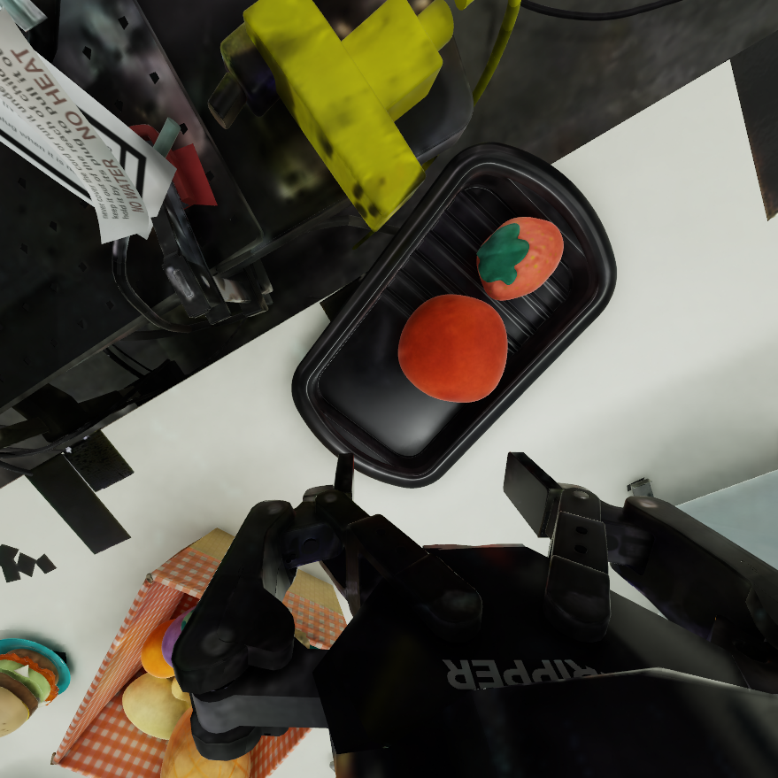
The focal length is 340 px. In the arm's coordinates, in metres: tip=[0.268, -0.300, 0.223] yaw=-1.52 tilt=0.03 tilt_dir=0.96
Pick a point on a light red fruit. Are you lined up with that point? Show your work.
Light red fruit: at (515, 243)
Going straight down, the gripper lands at: (400, 397)
Error right in the image ≈ 0.070 m
Error up in the image ≈ 0.116 m
Image right, in the arm's axes = (cos(yaw), sin(yaw)) = (cos(-1.52), sin(-1.52)) = (0.051, -0.999)
Image up, in the arm's axes = (-sin(yaw), cos(yaw)) = (0.999, 0.051)
Move = error right × image right + error up × image up = 0.070 × (0.051, -0.999) + 0.116 × (0.999, 0.051) = (0.119, -0.064) m
New position = tip + move = (0.268, -0.300) + (0.119, -0.064) = (0.387, -0.364) m
Distance to move = √(0.119² + (-0.064)²) = 0.135 m
Lined up (within 0.02 m)? 0.135 ≥ 0.02, so no
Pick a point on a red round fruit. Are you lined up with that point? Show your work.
Red round fruit: at (452, 337)
Going straight down, the gripper lands at: (400, 397)
Error right in the image ≈ 0.026 m
Error up in the image ≈ 0.057 m
Image right, in the arm's axes = (cos(yaw), sin(yaw)) = (cos(-1.52), sin(-1.52)) = (0.051, -0.999)
Image up, in the arm's axes = (-sin(yaw), cos(yaw)) = (0.999, 0.051)
Move = error right × image right + error up × image up = 0.026 × (0.051, -0.999) + 0.057 × (0.999, 0.051) = (0.058, -0.023) m
New position = tip + move = (0.268, -0.300) + (0.058, -0.023) = (0.326, -0.323) m
Distance to move = √(0.058² + (-0.023)²) = 0.062 m
Lined up (within 0.02 m)? 0.062 ≥ 0.02, so no
